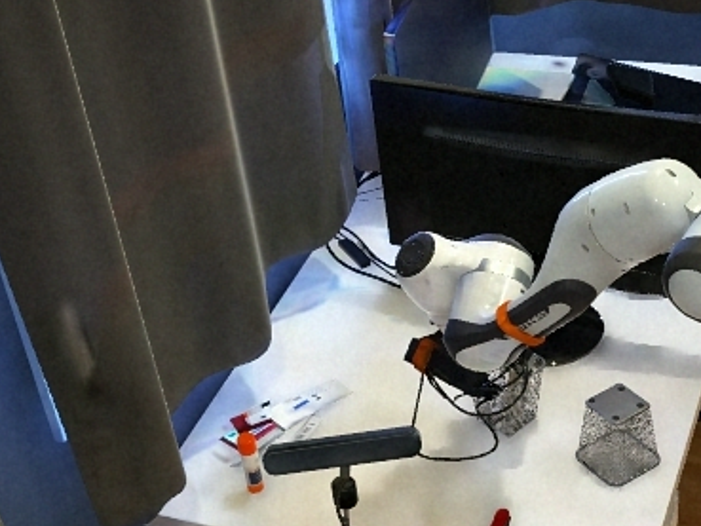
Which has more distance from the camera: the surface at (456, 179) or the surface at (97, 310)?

The surface at (456, 179) is the farther one.

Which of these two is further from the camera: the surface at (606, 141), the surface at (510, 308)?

The surface at (606, 141), by depth.

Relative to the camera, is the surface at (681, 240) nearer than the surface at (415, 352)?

yep

